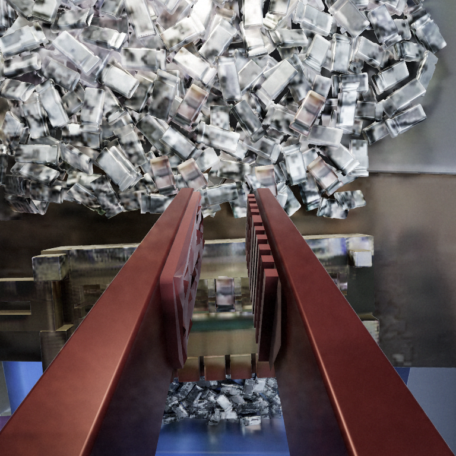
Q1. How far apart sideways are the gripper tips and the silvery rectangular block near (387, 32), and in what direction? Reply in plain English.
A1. Measured sideways from the fingers, the position of the silvery rectangular block near (387, 32) is 7.0 centimetres to the right.

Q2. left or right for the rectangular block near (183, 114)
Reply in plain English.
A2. To line up with the rectangular block near (183, 114), the gripper must shift left.

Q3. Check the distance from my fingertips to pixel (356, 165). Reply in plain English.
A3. Measured at the fingertips, my distance to pixel (356, 165) is 6.9 centimetres.

